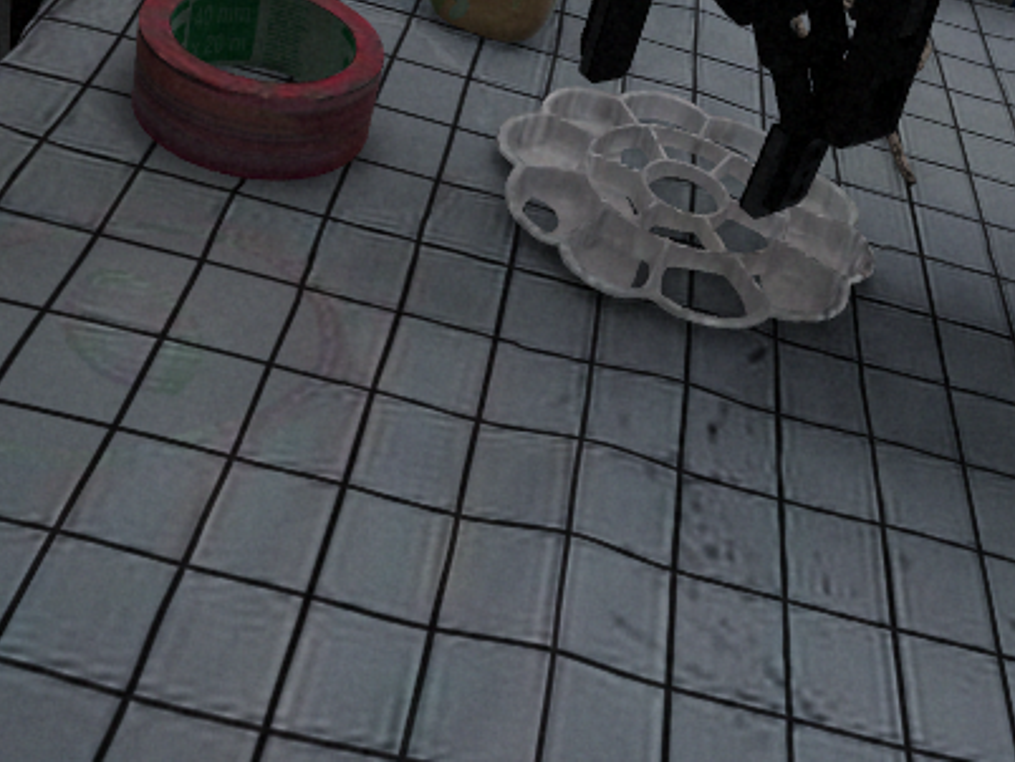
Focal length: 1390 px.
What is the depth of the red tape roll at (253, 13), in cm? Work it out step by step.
Real size ≈ 9.9 cm
Edges: (136, 57), (375, 97)
Size in pixels = sqrt((375 - 136)^2 + (97 - 57)^2) = 242 px
Depth = focal length * real size / size in pixels = 1390 * 9.9 / 242 = 56.9 cm
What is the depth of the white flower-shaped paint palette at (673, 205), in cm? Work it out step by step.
Real size ≈ 17.7 cm
Edges: (497, 147), (873, 272)
Size in pixels = sqrt((873 - 497)^2 + (272 - 147)^2) = 396 px
Depth = focal length * real size / size in pixels = 1390 * 17.7 / 396 = 62.1 cm
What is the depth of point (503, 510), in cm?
46.6
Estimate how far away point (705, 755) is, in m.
0.412
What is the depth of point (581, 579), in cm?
44.8
